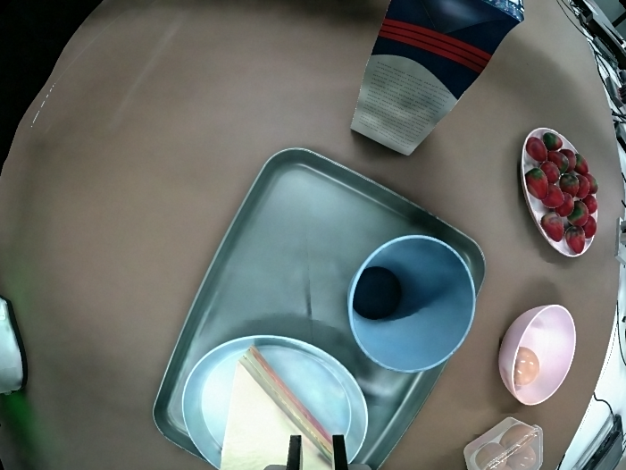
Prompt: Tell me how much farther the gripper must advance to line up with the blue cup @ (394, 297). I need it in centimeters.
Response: 10.8cm

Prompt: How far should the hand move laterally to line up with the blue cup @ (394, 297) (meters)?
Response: 0.074m to the right

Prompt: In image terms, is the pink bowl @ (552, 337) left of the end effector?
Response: No

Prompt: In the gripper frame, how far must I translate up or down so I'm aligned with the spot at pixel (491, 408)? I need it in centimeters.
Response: 6.4cm down

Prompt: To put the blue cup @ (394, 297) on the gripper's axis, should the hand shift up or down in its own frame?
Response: Up

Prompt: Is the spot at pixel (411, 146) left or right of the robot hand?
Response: Right

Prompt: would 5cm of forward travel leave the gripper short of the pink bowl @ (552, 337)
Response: Yes

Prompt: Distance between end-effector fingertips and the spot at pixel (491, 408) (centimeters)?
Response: 25.8cm

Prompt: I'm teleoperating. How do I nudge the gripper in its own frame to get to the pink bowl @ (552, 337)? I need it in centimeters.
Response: 30.2cm to the right, 2.2cm up, 10.5cm forward

